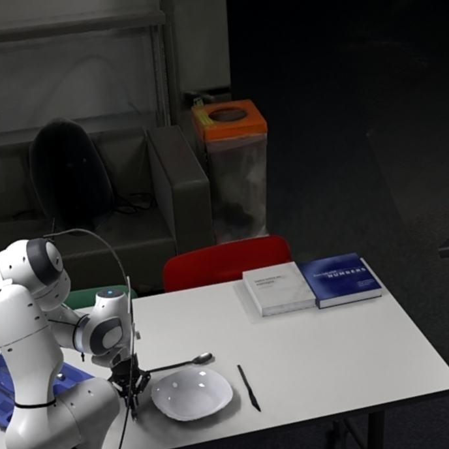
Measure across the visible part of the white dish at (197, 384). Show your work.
Actual size ≈ 21.1 cm
Opposite edges: (155, 405), (227, 382)
Size in pixels = √((227 - 155)² + (405 - 382)²) = 76 px
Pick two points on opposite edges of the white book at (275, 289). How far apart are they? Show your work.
Actual size ≈ 18.8 cm
Opposite edges: (250, 295), (307, 283)
Size in pixels = √((307 - 250)² + (295 - 283)²) = 58 px
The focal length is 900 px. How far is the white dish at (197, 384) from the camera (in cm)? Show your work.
Depth = focal length × actual size / size in pixels = 900 × 21.1 / 76 = 249.9 cm
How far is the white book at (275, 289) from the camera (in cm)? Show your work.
Depth = focal length × actual size / size in pixels = 900 × 18.8 / 58 = 291.7 cm
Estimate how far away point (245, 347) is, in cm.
268.2
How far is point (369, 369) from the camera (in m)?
2.561
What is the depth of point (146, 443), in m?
2.335
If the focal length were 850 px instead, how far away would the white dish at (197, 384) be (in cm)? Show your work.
Depth = focal length × actual size / size in pixels = 850 × 21.1 / 76 = 236.0 cm
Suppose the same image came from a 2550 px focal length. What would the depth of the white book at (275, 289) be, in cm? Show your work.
Depth = focal length × actual size / size in pixels = 2550 × 18.8 / 58 = 826.6 cm
